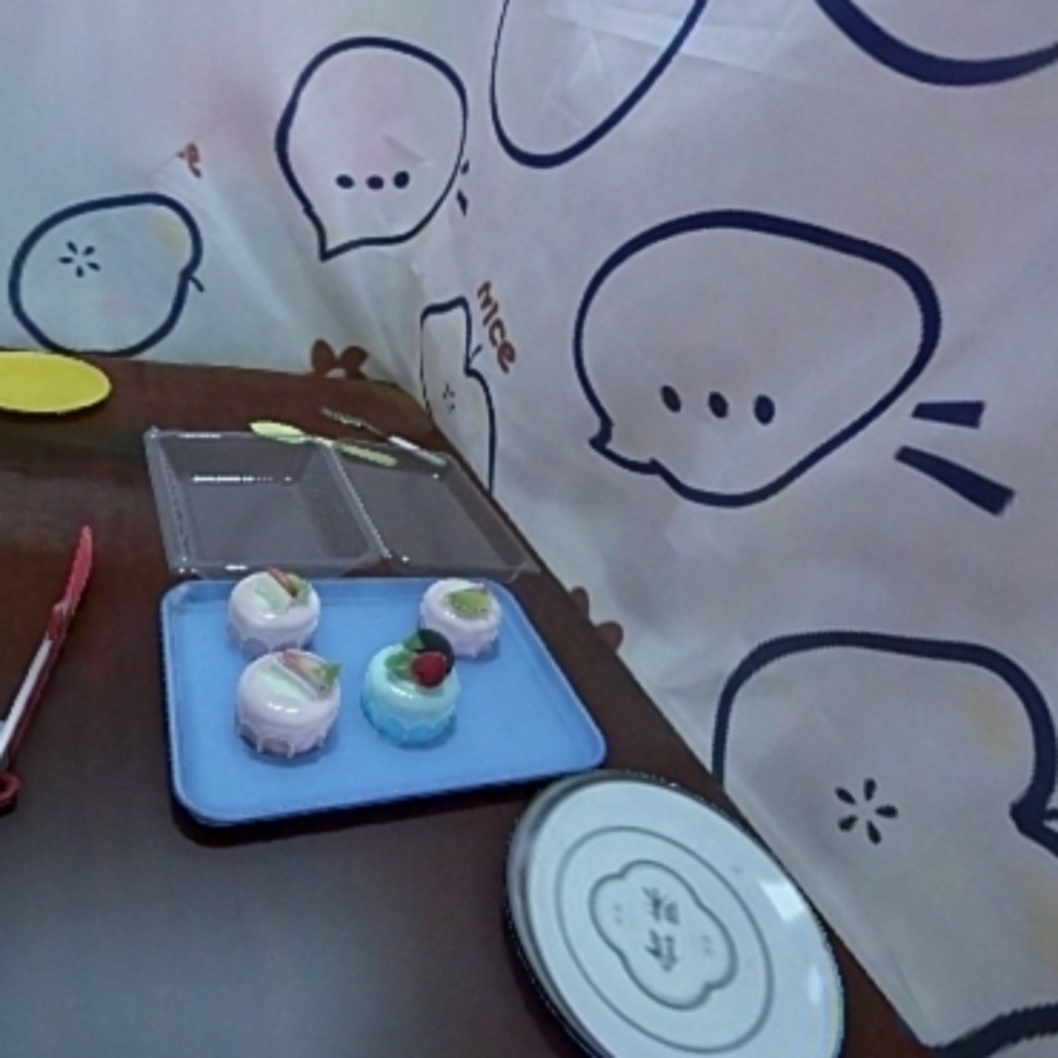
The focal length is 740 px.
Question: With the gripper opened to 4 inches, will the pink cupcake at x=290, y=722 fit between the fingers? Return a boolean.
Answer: true

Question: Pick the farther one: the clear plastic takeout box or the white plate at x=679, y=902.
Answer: the clear plastic takeout box

